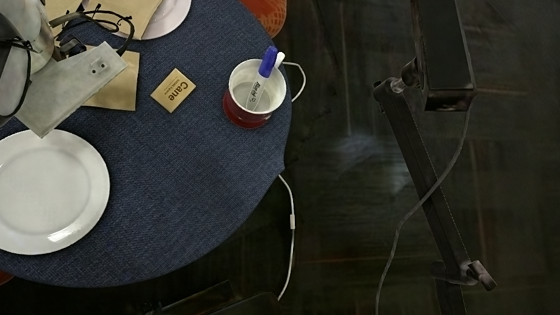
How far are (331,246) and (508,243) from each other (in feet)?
2.69

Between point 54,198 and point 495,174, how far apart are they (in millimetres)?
1701

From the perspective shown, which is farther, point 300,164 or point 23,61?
point 300,164

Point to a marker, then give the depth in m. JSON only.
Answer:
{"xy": [254, 94], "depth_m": 0.640}

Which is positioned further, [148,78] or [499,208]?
[499,208]

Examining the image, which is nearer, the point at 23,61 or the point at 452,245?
the point at 23,61

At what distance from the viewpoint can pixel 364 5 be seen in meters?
1.66

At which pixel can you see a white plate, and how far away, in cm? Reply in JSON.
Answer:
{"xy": [55, 185], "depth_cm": 58.1}

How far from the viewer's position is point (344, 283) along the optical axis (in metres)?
1.40

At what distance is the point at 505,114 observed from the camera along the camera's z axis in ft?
5.72

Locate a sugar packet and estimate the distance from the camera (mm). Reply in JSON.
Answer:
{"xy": [168, 91], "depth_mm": 652}

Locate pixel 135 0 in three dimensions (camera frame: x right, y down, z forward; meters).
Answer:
(-0.248, -0.269, 0.647)

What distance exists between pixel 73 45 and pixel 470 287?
5.314ft

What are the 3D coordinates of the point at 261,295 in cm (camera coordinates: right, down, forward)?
(-3.0, 22.0, 59.8)

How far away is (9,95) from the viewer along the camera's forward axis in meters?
0.34

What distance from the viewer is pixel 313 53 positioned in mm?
1552

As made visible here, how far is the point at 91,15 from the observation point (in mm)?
635

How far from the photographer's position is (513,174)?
1690 mm

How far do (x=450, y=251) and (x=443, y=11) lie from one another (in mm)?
252

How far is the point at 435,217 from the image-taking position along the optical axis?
0.42m
